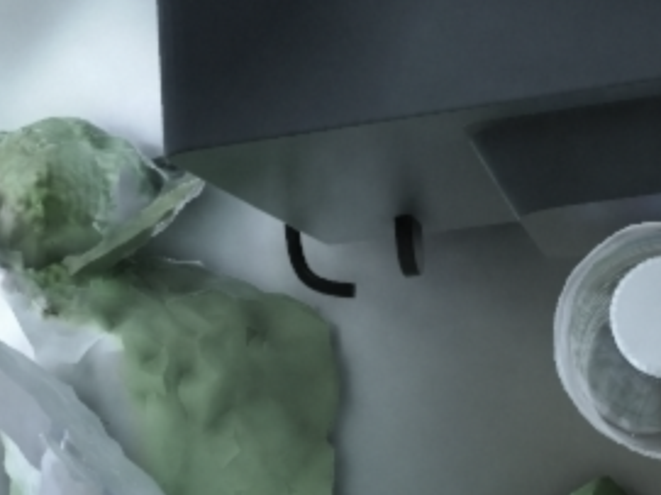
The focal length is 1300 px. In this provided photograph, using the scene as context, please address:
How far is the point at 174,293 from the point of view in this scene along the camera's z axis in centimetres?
51.5

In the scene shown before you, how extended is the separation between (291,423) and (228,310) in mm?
50

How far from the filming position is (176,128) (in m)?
0.33

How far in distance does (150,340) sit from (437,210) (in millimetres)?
122

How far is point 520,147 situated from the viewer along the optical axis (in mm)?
340

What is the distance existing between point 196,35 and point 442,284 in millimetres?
208

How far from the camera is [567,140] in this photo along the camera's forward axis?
0.34 m

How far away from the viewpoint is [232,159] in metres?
0.35

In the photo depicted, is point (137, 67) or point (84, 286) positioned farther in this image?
point (137, 67)

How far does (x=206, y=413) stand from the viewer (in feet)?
1.61

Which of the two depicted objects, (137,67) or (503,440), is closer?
(503,440)

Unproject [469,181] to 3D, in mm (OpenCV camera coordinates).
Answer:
(43, -20, 404)

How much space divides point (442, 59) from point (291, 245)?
191mm

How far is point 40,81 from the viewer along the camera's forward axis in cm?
57.5

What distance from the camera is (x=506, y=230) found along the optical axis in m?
0.51

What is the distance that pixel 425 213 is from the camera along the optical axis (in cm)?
45.3

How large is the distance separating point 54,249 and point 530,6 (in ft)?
0.84

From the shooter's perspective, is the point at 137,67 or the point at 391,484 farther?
the point at 137,67

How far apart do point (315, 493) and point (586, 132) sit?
0.22 metres

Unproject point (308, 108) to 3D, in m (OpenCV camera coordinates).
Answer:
(-0.005, -0.035, 0.325)

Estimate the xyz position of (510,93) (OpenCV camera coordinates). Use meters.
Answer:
(0.043, -0.037, 0.312)
